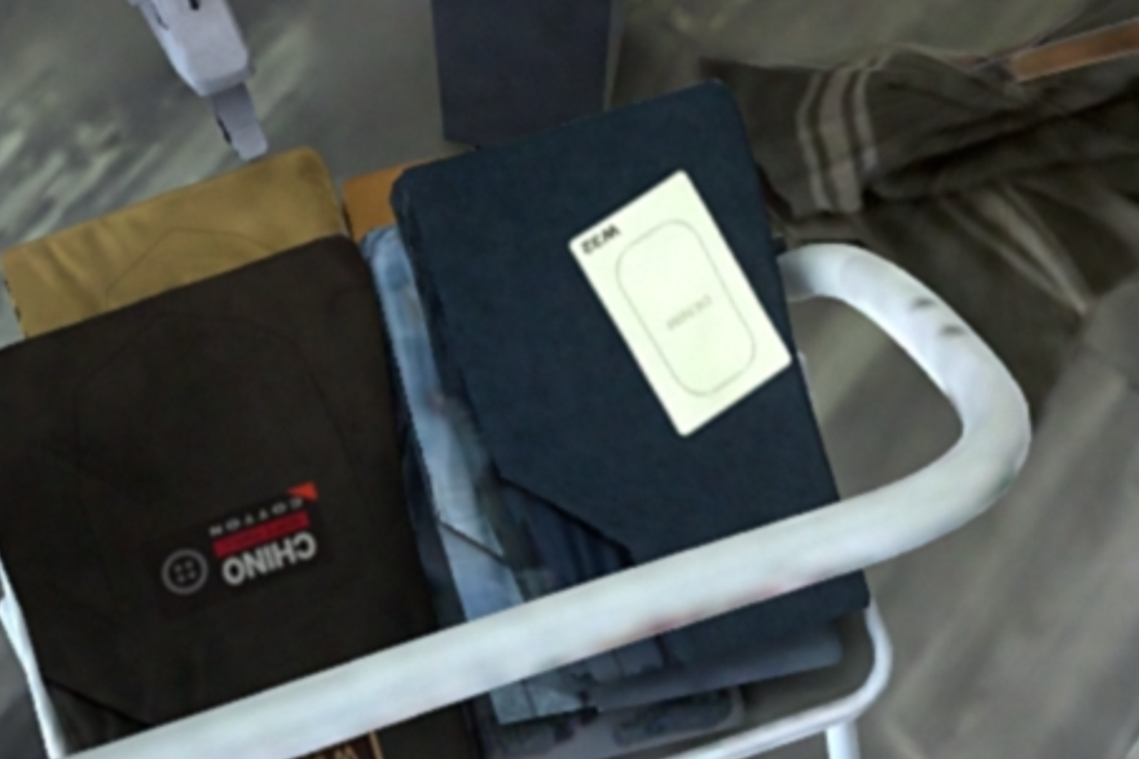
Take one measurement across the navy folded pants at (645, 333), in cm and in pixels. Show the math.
Real size ≈ 16.9 cm
Opposite edges: (443, 392), (784, 293)
Size in the image = sqrt((784 - 443)^2 + (392 - 293)^2) = 355 px
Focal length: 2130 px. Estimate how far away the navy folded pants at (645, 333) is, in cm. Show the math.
Distance from the camera = focal length * real size / size in the image = 2130 * 16.9 / 355 = 101.4 cm
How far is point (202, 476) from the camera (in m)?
1.002
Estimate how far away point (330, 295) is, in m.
1.027
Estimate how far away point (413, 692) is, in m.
0.747
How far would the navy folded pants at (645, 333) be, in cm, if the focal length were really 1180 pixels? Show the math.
Distance from the camera = focal length * real size / size in the image = 1180 * 16.9 / 355 = 56.2 cm
